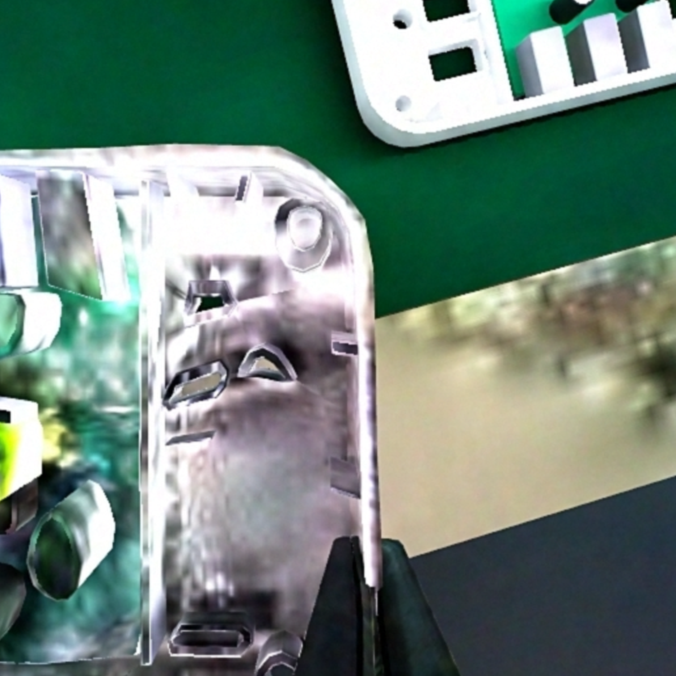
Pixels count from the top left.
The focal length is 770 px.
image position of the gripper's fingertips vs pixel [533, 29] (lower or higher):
Lower
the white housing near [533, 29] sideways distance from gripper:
Right by 1.5 in
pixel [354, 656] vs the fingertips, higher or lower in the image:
Lower
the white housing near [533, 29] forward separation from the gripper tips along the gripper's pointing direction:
4.0 in
